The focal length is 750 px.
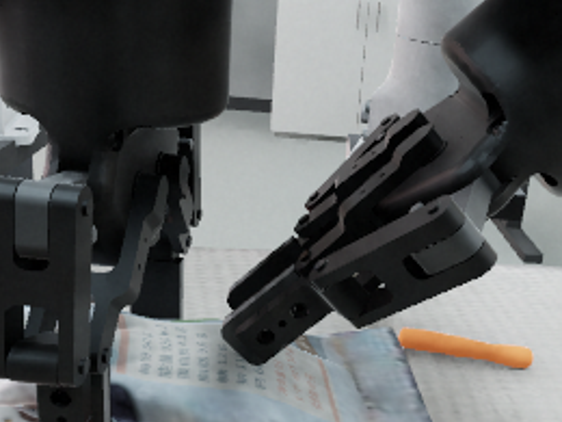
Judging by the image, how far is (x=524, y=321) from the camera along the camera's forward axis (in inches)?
19.93

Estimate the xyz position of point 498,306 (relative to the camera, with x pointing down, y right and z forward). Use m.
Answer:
(0.070, 0.158, 0.527)

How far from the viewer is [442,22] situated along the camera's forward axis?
2.211ft

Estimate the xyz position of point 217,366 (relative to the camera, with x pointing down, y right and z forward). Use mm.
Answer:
(57, -23, 277)

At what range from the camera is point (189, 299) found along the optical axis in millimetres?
513

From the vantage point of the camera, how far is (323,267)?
244mm

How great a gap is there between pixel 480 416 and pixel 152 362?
0.664 feet

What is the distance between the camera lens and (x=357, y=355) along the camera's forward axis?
341 mm

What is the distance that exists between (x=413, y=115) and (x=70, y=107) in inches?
4.72

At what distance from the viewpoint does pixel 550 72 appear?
22.7 centimetres

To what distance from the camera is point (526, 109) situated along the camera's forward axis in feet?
0.752

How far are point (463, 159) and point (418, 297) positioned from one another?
0.152 feet

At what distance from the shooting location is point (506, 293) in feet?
1.804

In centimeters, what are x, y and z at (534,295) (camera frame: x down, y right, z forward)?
(6.4, 19.4, 54.9)

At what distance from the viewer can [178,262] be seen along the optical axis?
33.5 cm
